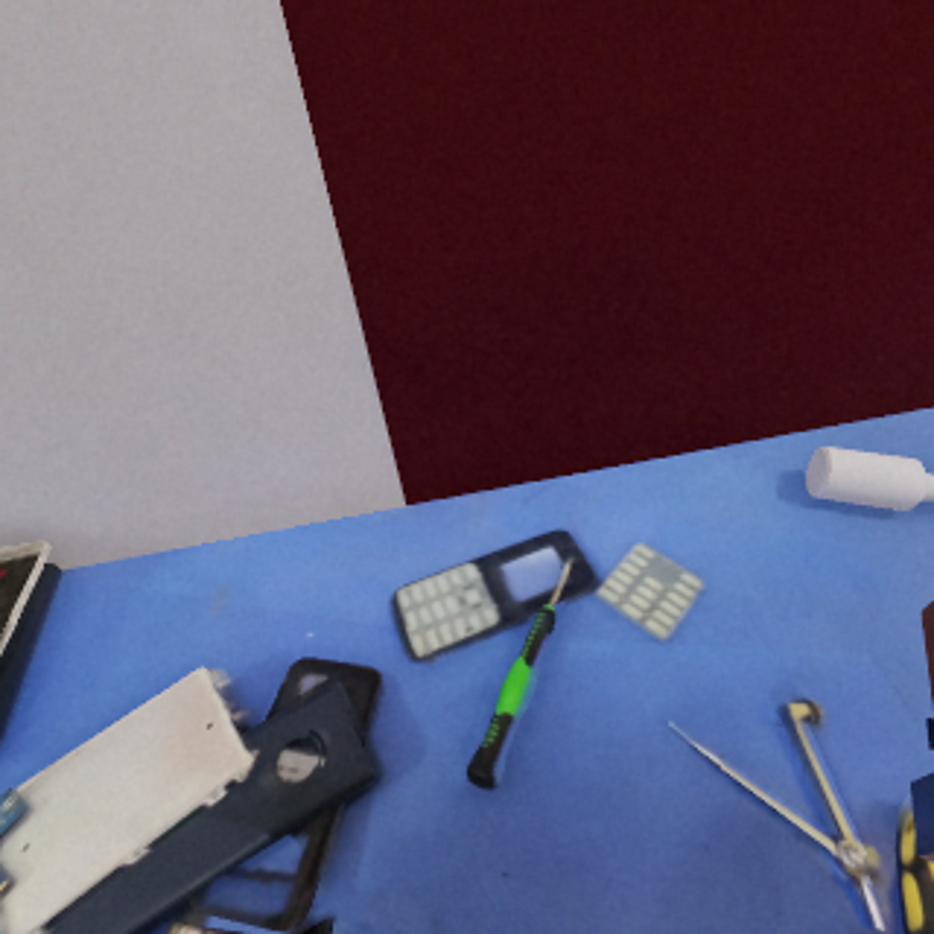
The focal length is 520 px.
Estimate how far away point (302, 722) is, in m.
0.25
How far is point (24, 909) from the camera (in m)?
0.20
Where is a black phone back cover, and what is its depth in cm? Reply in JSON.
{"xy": [293, 783], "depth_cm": 22.9}
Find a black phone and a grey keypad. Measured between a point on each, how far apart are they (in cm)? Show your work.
Black phone: at (442, 605), depth ≈ 29.3 cm
Grey keypad: at (666, 588), depth ≈ 30.1 cm
Gap in the image plane ≈ 13.0 cm
Depth gap = 30.1 - 29.3 = 0.8 cm
Total distance = √(gap in the image plane² + depth gap²) = √(13.0² + 0.8²) = 13.0 cm
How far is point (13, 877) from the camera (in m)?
0.20
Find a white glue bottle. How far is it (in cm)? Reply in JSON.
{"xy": [842, 465], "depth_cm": 32.4}
